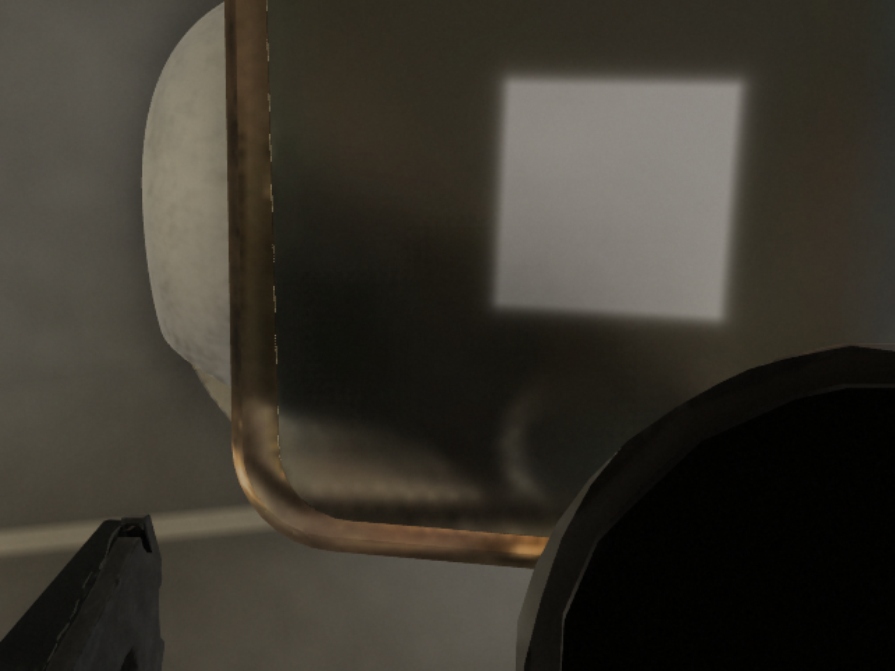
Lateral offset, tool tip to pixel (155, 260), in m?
left: 0.053 metres
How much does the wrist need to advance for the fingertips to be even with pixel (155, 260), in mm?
about 46 millimetres
